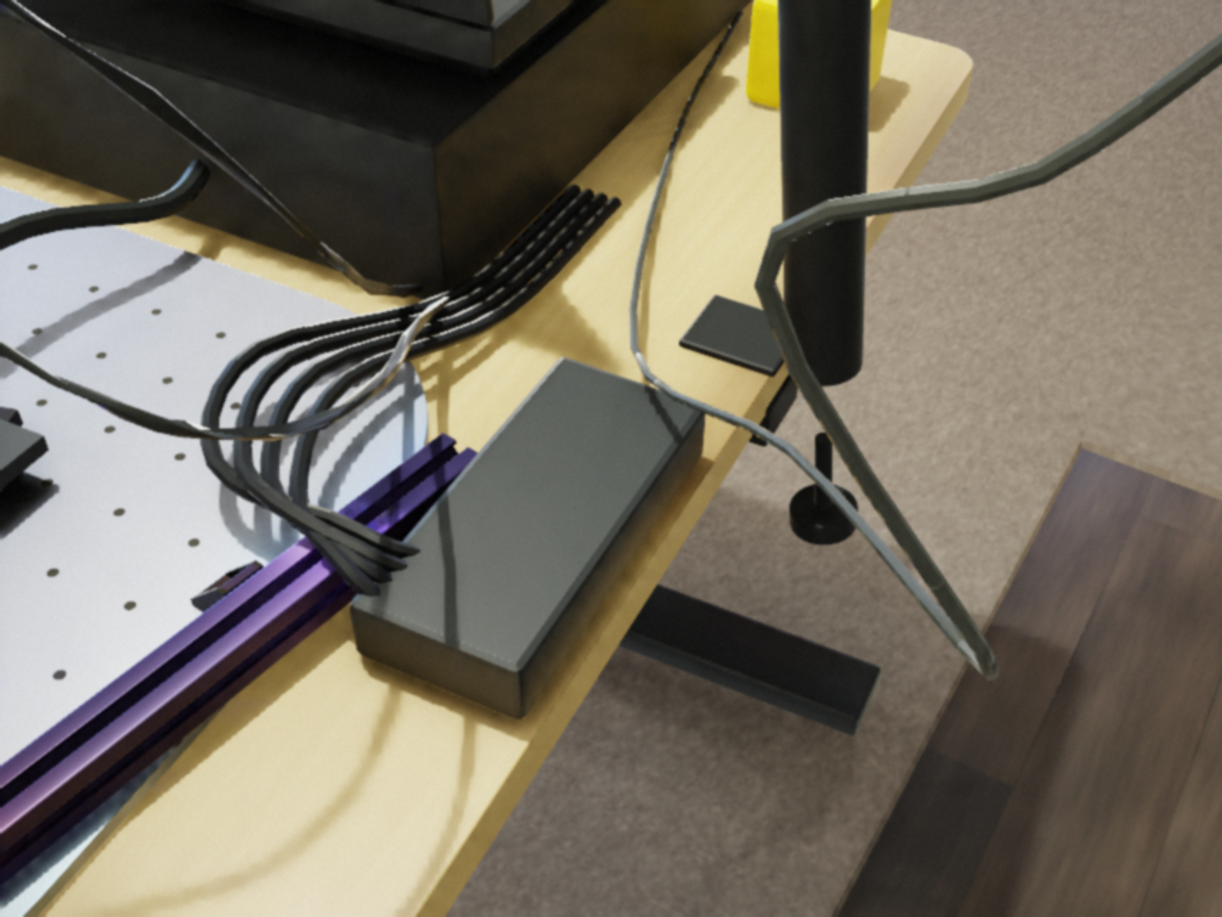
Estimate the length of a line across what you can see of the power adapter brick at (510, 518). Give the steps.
Real size: about 8.3 cm
Endpoints: (454, 481), (611, 587)
Size in the image = sqrt((611 - 454)^2 + (587 - 481)^2) = 189 px
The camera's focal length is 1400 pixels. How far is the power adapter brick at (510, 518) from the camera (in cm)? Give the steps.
Depth = focal length * real size / size in the image = 1400 * 8.3 / 189 = 61.5 cm
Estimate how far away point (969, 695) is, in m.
1.51
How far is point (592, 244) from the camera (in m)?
0.81
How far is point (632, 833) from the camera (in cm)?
135.4
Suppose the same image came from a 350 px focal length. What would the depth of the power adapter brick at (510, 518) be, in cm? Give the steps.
Depth = focal length * real size / size in the image = 350 * 8.3 / 189 = 15.4 cm
